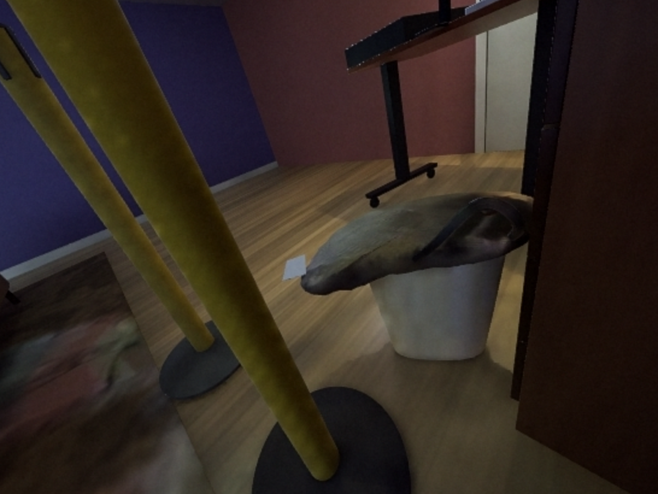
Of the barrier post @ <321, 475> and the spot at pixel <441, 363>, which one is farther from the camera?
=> Probably the spot at pixel <441, 363>.
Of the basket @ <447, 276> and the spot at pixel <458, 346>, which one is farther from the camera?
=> Probably the spot at pixel <458, 346>.
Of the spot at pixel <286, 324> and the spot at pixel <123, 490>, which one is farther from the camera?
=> Probably the spot at pixel <286, 324>.
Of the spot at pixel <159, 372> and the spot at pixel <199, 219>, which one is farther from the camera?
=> Probably the spot at pixel <159, 372>.
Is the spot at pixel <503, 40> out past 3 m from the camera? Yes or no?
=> No
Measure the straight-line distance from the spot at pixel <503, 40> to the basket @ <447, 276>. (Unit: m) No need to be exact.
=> I'd say 2.11 m.
